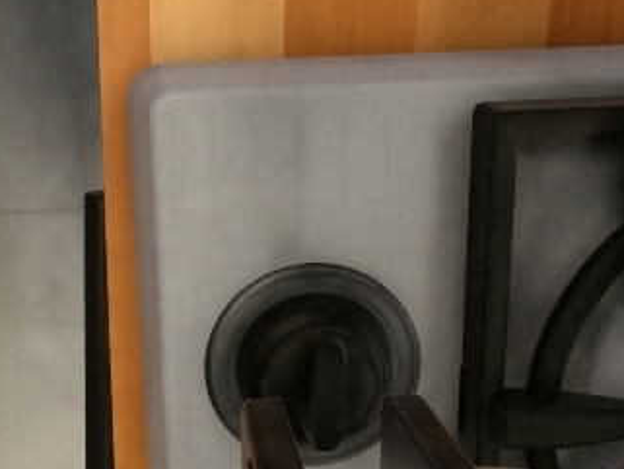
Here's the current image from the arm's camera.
depth from camera for pixel (580, 53)
Answer in cm. Leave out the unit.
21.9
depth from camera for pixel (333, 174)
Answer in cm. Leave out the unit.
20.7
depth from camera for pixel (461, 444)
Answer in cm. Leave out the unit.
22.3
depth from camera for pixel (523, 364)
Answer in cm. Leave out the unit.
22.4
depth from camera for pixel (162, 366)
Answer in cm. Leave out the unit.
21.2
depth from camera for pixel (541, 148)
Answer in cm. Leave out the unit.
21.3
Depth to pixel (61, 36), please. Answer in cm. Leave out the unit.
74.9
